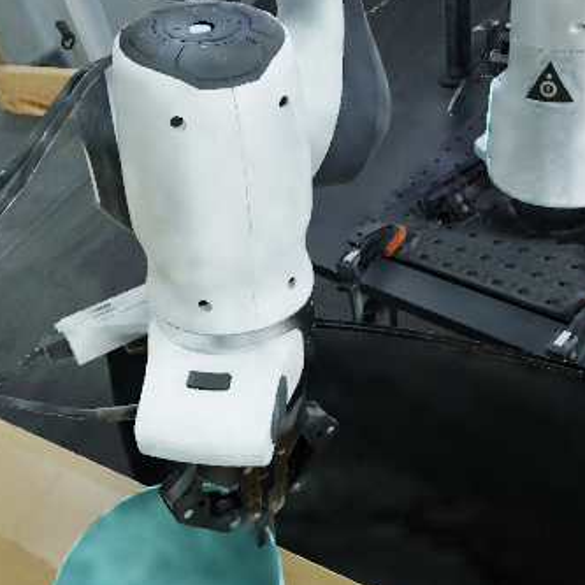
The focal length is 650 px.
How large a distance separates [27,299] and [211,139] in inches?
81.22

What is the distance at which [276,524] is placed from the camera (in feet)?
2.23

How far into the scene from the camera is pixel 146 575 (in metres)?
0.51

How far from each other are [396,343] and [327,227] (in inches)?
10.18

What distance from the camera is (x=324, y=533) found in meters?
0.67

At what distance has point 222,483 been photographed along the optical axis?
0.40m

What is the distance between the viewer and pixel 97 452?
5.305 feet

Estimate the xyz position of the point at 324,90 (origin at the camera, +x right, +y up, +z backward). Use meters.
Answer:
(0.017, 0.109, -0.351)

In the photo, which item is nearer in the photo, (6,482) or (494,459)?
(494,459)

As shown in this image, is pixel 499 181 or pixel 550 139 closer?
pixel 550 139

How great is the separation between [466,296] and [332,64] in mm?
329

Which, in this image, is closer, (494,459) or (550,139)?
(494,459)

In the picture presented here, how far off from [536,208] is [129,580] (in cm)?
52.5

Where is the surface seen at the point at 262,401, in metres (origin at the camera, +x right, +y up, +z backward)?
(-0.014, -0.050, -0.294)

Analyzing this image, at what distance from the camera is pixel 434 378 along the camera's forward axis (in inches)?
19.87

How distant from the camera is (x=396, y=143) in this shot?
0.84 meters

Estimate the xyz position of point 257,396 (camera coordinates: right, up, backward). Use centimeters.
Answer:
(-1.6, -4.8, -29.6)

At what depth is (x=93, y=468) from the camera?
2.004 ft

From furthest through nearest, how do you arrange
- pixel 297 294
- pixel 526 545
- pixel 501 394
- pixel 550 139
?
pixel 550 139
pixel 526 545
pixel 501 394
pixel 297 294

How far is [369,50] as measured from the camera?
356mm

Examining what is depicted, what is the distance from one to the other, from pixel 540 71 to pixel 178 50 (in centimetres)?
40.5

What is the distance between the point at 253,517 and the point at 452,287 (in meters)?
0.31

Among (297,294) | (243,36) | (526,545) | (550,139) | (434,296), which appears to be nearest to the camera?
(243,36)
